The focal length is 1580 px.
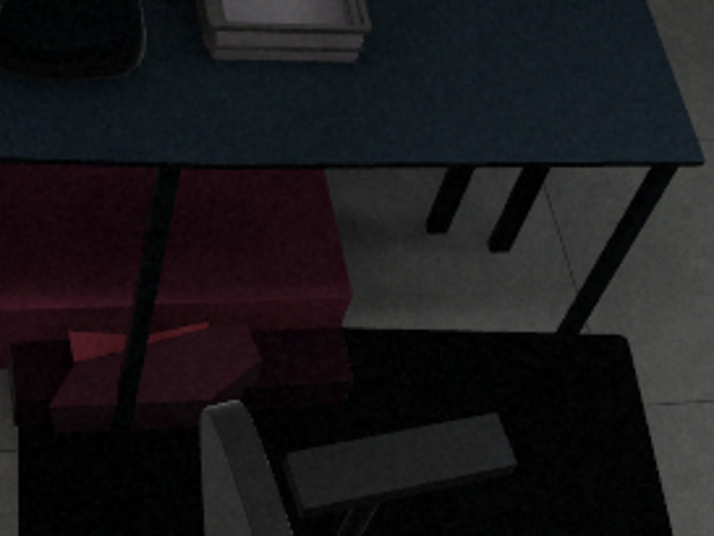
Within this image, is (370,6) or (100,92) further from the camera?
(370,6)

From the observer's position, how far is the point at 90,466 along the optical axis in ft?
8.042

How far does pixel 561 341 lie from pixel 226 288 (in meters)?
0.528

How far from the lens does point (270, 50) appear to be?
78.67 inches

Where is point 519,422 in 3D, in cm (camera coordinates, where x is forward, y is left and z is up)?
(266.1, -27.4, -26.1)

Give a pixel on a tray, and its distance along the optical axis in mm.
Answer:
(309,1), 2082 mm

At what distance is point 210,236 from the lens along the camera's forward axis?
254.4 cm

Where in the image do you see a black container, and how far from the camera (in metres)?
[98,16], 1.856 metres

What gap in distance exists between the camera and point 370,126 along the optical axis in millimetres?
1986

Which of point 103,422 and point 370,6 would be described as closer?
point 370,6

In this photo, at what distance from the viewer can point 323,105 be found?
1.989m

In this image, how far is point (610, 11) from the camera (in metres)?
2.206

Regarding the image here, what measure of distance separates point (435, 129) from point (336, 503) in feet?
1.727

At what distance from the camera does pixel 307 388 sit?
100.11 inches

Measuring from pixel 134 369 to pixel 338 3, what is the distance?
603 millimetres

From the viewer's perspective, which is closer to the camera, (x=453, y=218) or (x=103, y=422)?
(x=103, y=422)

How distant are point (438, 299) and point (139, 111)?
977 mm

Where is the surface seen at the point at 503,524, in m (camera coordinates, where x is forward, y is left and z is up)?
(2.540, -0.236, -0.416)

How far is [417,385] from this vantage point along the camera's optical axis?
266.1cm
